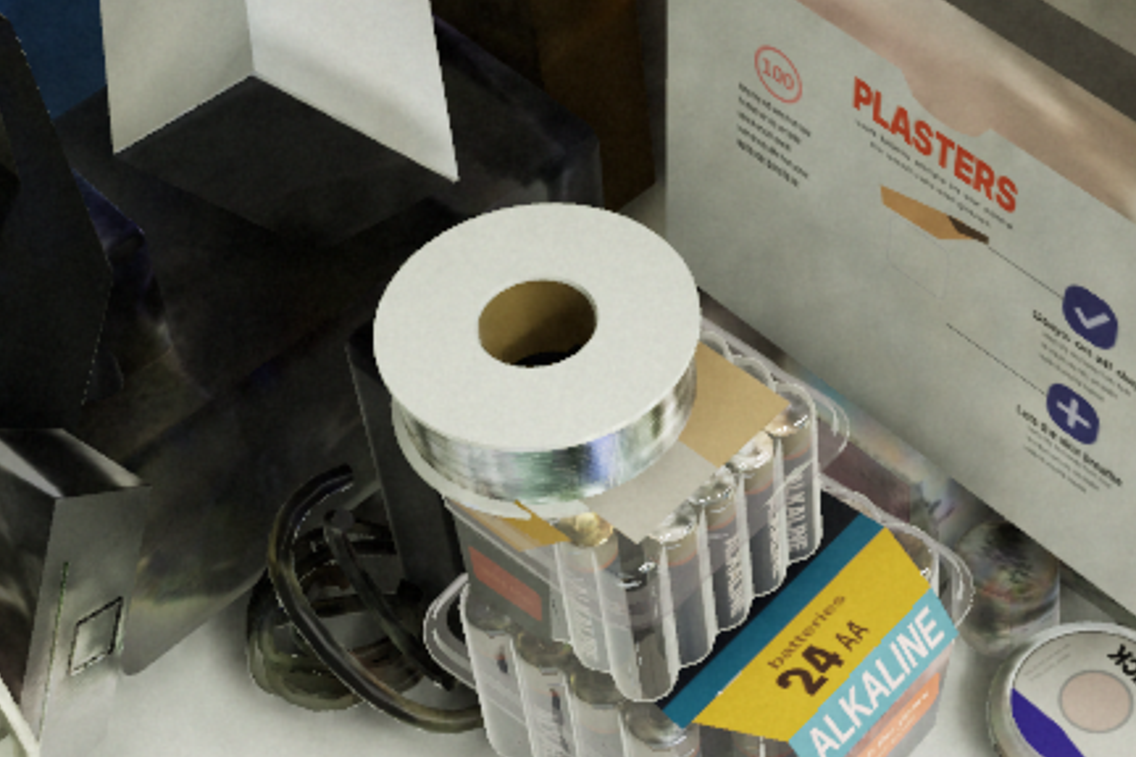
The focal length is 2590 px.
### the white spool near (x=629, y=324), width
2.3 inches

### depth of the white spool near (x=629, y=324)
18.5 inches

